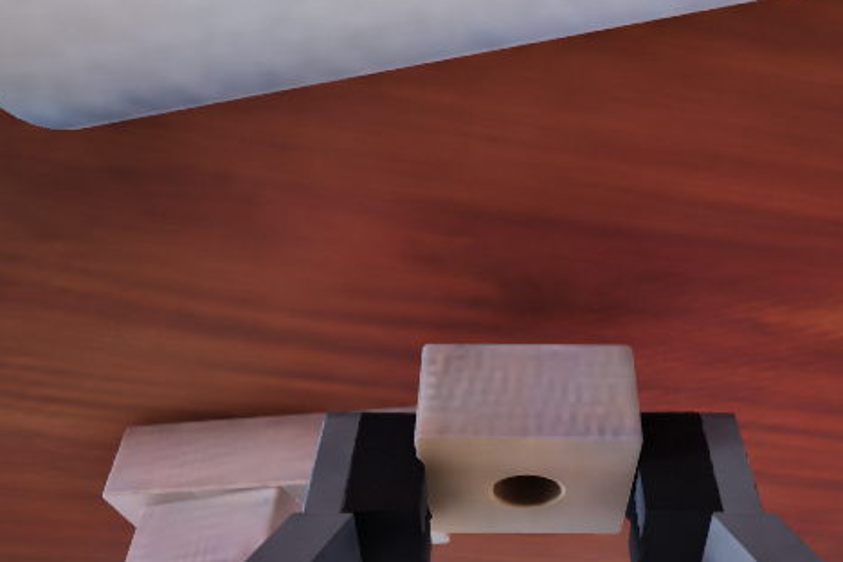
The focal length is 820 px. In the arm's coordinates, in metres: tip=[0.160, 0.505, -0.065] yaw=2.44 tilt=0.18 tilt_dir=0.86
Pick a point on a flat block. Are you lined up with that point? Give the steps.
Flat block: at (202, 471)
Going straight down, the gripper lands at: (527, 307)
Error right in the picture ≈ -0.061 m
Error up in the picture ≈ -0.037 m
Picture right, in the arm's axes = (cos(yaw), sin(yaw)) = (cos(2.44), sin(2.44)) = (-0.764, 0.645)
Picture up, in the arm's axes = (-sin(yaw), cos(yaw)) = (-0.645, -0.764)
Move = error right * picture right + error up * picture up = -0.061 * (-0.764, 0.645) + (-0.037) * (-0.645, -0.764) = (0.070, -0.011) m
Goal = tip + move = (0.160, 0.505) + (0.070, -0.011) = (0.230, 0.494) m
Length of the move = sqrt(0.070^2 + (-0.011)^2) = 0.071 m
Lined up (within 0.02 m)? 0.071 >= 0.02, so no
